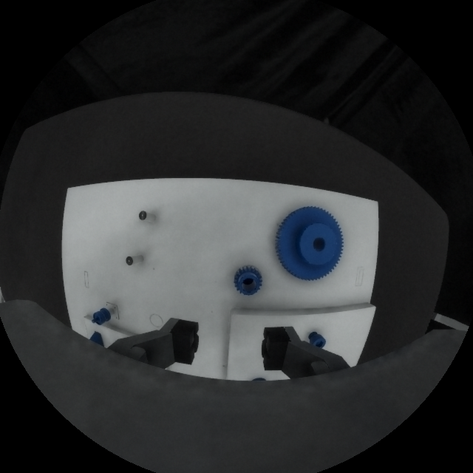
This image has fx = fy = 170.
Distance from the fingertips to the blue stepped cylinder near (103, 312): 14 centimeters.
From the end effector fingertips to the spot at (199, 96) it is 23 centimeters.
The sideways and vertical offset from the gripper's axis to the blue toothed disc near (298, 265) is 5 centimeters to the right and 3 centimeters up.
Relative to where the gripper currently aims, the spot at (89, 318) lies 17 centimeters to the left and 5 centimeters down.
Using the gripper's own axes, the move from the fingertips to the spot at (202, 267) is 3 centimeters to the left, 3 centimeters up and 6 centimeters forward.
The fingertips would draw level with the blue toothed disc near (298, 265) after a forward move of 5 centimeters.
The remaining forward travel before the fingers are even with the spot at (89, 318) is 5 centimeters.
